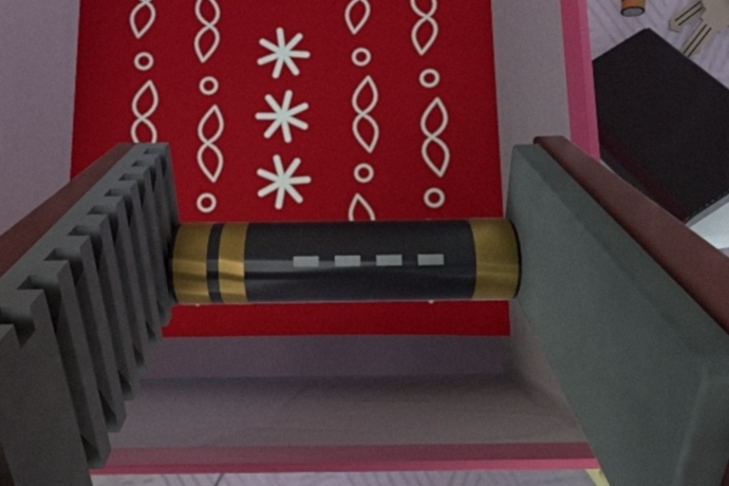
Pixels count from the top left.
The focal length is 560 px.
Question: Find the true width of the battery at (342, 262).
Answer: 1.0 centimetres

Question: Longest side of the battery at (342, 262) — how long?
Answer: 4.2 centimetres

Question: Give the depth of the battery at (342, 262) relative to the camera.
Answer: 6.8 centimetres

